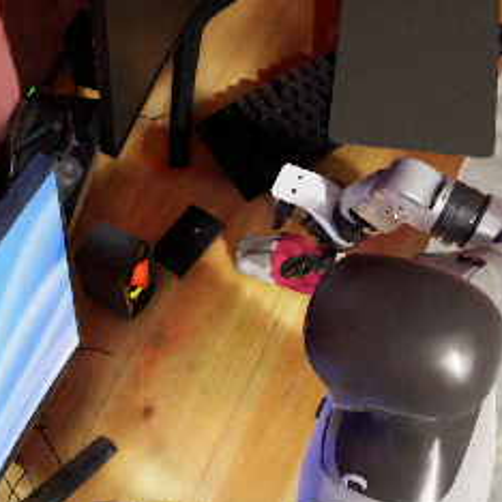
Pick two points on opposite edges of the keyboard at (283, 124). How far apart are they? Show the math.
Physical size ≈ 18.0 cm
Edges: (218, 164), (332, 96)
Apparent size = √((332 - 218)² + (164 - 96)²) = 133 px
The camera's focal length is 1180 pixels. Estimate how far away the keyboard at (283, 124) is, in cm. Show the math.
Distance = focal length · physical size / apparent size = 1180 · 18.0 / 133 = 159.7 cm
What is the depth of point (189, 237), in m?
1.488
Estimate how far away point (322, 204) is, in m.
1.310
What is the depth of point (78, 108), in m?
1.577
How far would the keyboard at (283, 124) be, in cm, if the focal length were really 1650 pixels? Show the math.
Distance = focal length · physical size / apparent size = 1650 · 18.0 / 133 = 223.3 cm
